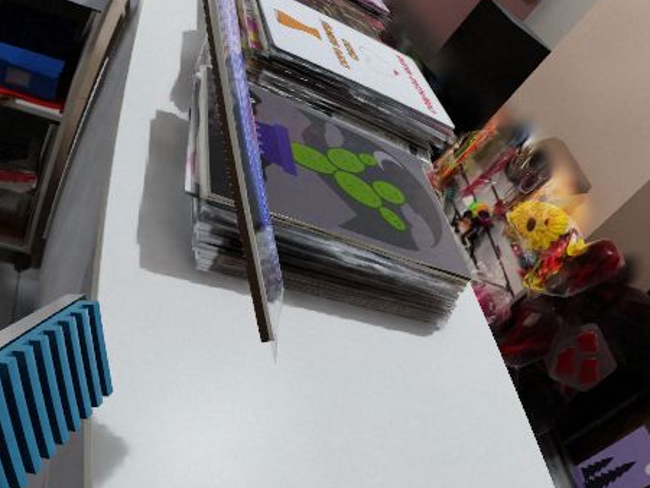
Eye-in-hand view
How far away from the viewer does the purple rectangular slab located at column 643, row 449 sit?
1540 mm
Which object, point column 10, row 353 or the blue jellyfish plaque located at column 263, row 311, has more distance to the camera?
the blue jellyfish plaque located at column 263, row 311
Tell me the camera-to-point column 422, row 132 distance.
745 mm
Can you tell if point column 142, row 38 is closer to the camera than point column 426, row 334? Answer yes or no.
no
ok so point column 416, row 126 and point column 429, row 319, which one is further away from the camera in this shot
point column 416, row 126
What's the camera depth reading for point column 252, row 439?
388 mm
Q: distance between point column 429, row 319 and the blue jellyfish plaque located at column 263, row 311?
491 mm
